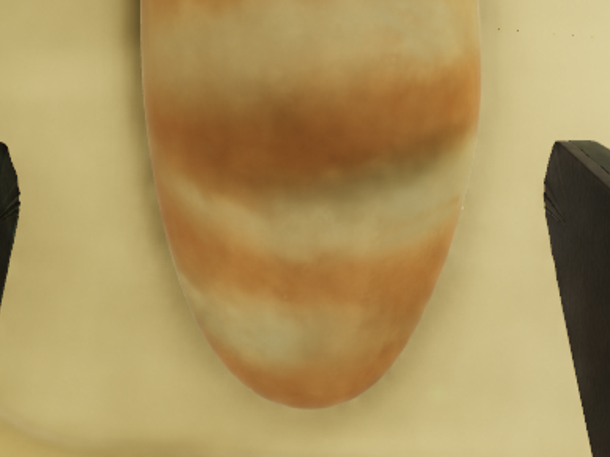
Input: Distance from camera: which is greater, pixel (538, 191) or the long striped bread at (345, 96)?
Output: pixel (538, 191)
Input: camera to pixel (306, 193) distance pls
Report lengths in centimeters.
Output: 17 cm
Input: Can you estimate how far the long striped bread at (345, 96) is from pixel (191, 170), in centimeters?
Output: 3 cm
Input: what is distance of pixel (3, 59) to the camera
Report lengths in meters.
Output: 0.20 m
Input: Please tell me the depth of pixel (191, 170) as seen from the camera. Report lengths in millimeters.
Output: 176 mm
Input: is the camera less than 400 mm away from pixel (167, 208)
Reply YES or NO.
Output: YES
